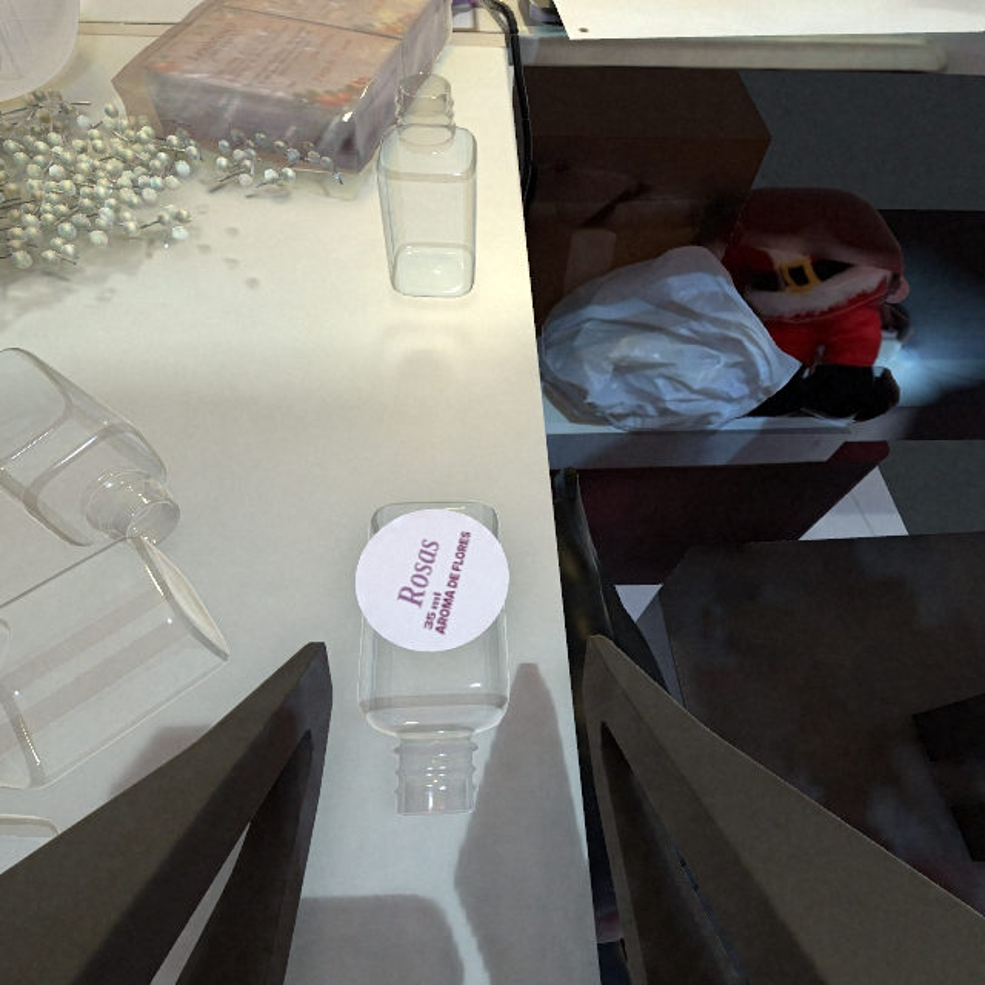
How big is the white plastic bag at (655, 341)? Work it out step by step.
Actual size ~ 18.8 cm
Endpoints: (603, 275), (719, 421)
Size in pixels = sqrt((719 - 603)**2 + (421 - 275)**2) = 186 px
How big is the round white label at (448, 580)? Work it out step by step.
Actual size ~ 3.0 cm
Endpoints: (355, 580), (509, 580)
Size in pixels = 509 - 355 = 154 px
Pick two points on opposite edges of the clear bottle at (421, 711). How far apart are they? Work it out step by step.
Actual size ~ 2.7 cm
Endpoints: (364, 715), (507, 707)
Size in pixels = sqrt((507 - 364)**2 + (715 - 707)**2) = 143 px
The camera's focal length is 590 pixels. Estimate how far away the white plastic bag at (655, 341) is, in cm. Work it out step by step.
Distance = focal length * actual size / size in pixels = 590 * 18.8 / 186 = 59.6 cm
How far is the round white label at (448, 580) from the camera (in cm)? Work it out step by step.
Distance = focal length * actual size / size in pixels = 590 * 3.0 / 154 = 11.5 cm
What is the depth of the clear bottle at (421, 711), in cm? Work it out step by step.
Distance = focal length * actual size / size in pixels = 590 * 2.7 / 143 = 11.1 cm
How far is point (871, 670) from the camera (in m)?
0.710
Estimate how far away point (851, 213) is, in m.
0.668
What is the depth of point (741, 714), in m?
0.678
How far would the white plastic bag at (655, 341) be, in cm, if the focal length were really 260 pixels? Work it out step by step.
Distance = focal length * actual size / size in pixels = 260 * 18.8 / 186 = 26.3 cm
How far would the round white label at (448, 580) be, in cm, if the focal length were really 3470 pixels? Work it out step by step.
Distance = focal length * actual size / size in pixels = 3470 * 3.0 / 154 = 67.6 cm
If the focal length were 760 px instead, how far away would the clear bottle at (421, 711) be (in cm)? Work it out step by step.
Distance = focal length * actual size / size in pixels = 760 * 2.7 / 143 = 14.3 cm
